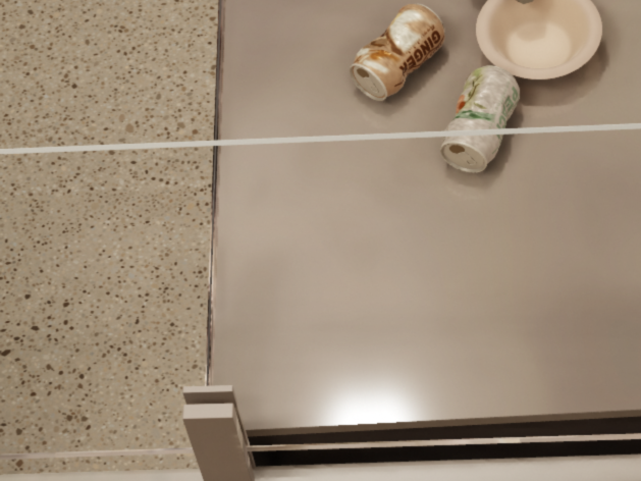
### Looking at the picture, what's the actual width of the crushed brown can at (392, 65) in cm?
6

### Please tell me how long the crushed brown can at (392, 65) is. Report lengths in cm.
12

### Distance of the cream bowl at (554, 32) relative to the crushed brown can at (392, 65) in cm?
21

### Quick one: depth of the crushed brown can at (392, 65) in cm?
223

